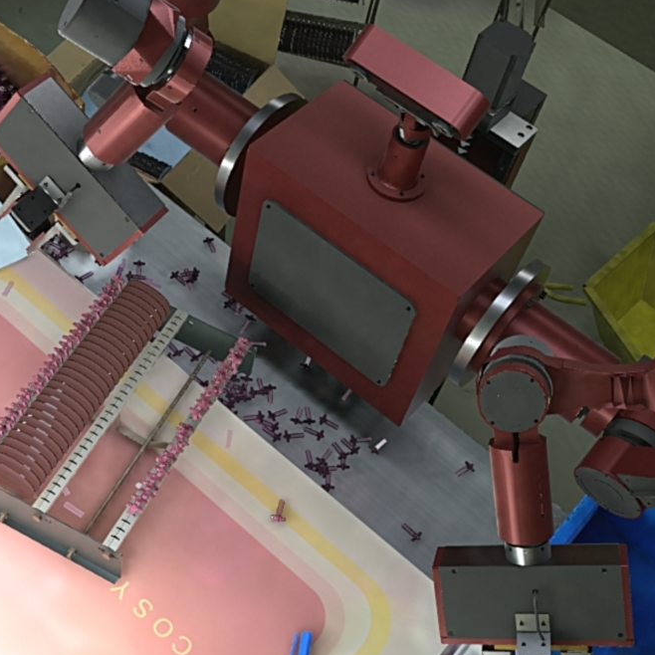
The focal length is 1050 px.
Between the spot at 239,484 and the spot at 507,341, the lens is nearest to the spot at 507,341.
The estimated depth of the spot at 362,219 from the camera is 116.9 centimetres.
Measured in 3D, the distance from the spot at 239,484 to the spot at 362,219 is 33.0 centimetres.
